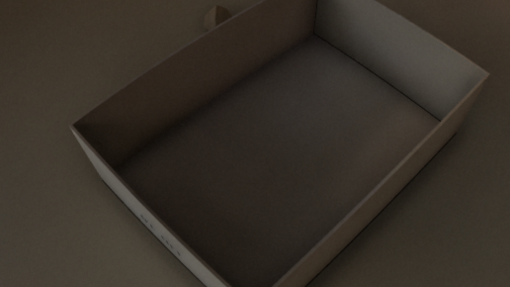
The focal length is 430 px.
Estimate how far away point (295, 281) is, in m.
0.163
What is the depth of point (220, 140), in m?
0.228
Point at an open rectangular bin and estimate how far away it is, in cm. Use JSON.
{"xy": [283, 83], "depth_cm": 24.8}
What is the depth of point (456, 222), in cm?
21.6
